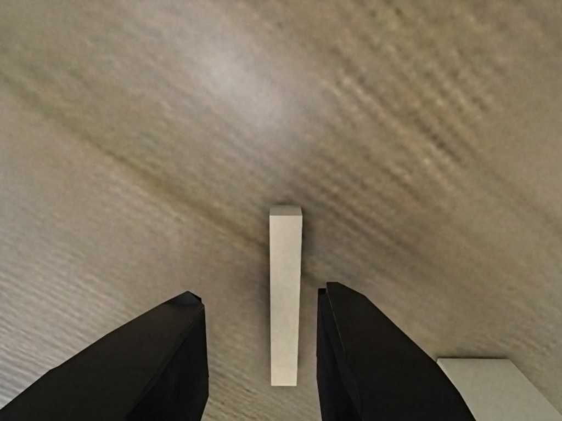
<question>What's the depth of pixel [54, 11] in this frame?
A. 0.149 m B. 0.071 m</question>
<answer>B</answer>
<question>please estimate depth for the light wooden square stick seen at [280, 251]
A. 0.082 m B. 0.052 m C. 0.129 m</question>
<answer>A</answer>
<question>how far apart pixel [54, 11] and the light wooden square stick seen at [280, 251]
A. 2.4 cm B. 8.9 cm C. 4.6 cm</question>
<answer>B</answer>
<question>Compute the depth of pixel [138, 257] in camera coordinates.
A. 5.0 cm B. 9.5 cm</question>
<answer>B</answer>
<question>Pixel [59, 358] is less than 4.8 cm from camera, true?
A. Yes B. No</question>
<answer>B</answer>
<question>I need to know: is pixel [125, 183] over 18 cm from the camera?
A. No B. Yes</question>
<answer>A</answer>
